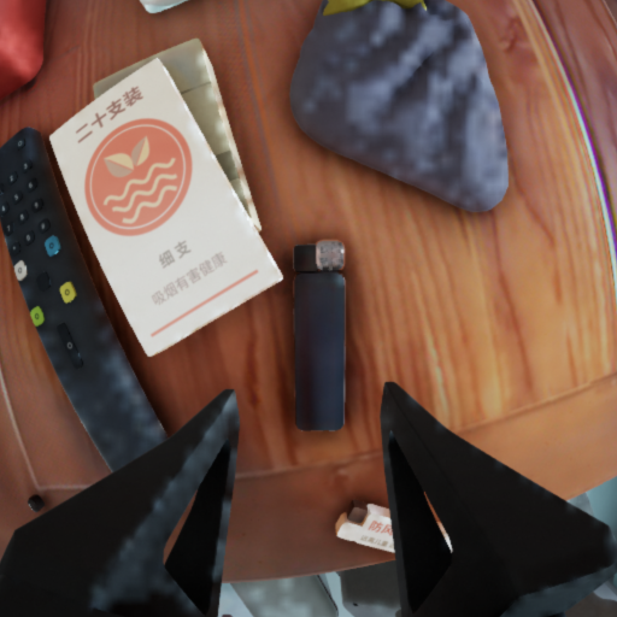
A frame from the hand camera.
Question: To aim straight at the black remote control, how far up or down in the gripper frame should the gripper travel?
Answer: Up 1.4 centimeters

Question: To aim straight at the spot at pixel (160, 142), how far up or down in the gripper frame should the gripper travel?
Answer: Up 7.0 centimeters

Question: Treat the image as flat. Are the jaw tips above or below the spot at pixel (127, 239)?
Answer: Below

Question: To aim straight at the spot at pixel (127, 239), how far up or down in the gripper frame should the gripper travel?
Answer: Up 3.9 centimeters

